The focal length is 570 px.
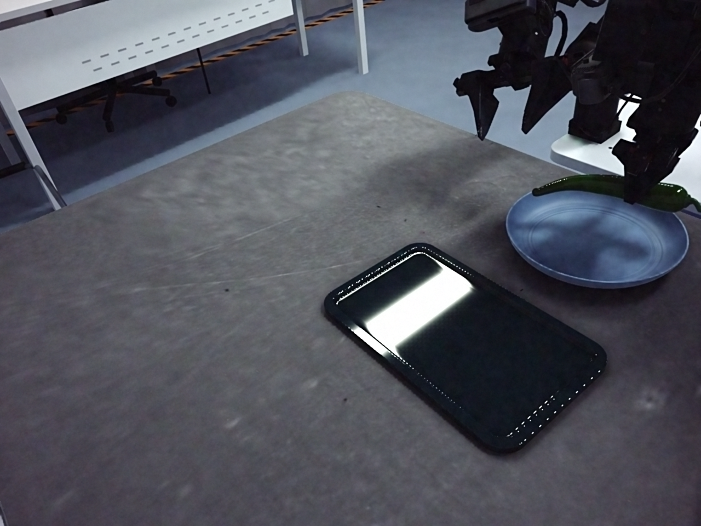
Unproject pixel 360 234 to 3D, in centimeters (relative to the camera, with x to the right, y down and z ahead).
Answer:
(1.3, -3.8, 74.2)

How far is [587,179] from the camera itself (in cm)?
66.5

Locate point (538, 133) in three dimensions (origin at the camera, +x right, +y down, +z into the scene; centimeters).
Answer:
(81.8, -56.3, 246.2)

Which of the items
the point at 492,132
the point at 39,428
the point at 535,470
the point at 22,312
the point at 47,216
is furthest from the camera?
the point at 492,132

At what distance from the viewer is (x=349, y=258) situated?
70.5 centimetres

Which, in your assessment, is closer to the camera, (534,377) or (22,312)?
(534,377)

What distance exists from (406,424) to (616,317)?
0.254 meters

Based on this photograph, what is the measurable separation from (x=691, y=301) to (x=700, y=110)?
19.3cm

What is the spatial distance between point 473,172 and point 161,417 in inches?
21.38

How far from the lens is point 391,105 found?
1041 mm

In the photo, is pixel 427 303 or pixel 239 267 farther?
pixel 239 267

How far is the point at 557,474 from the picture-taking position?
461 mm

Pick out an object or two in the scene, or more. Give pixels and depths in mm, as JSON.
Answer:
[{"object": "dark teal tray", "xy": [443, 347], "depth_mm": 574}, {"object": "green chili pepper", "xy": [600, 187], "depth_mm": 659}]

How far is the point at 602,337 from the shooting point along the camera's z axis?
0.567m

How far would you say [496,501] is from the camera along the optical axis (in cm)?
44.8

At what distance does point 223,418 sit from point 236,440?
30 millimetres

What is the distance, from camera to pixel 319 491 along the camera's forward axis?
0.470 meters

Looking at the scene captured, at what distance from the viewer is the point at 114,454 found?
20.36 inches
